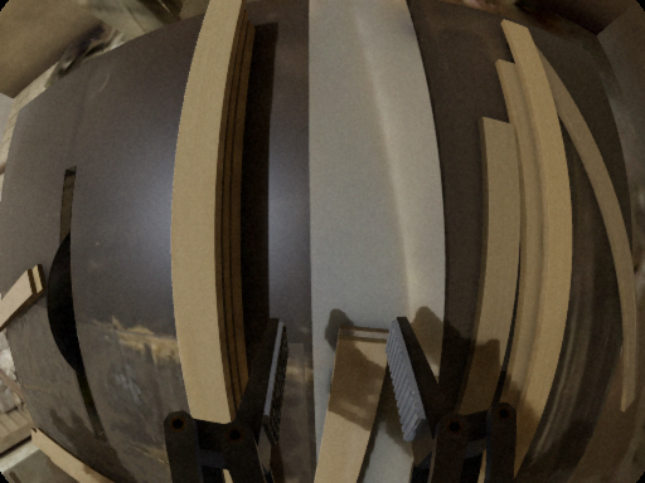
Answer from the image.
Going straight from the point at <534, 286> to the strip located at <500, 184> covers 91 millimetres.
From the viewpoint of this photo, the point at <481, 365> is 181 millimetres away.
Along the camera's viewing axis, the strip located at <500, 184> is 183 millimetres out.
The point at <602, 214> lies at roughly 182 millimetres from the camera.
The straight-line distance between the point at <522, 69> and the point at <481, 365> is 272 millimetres.
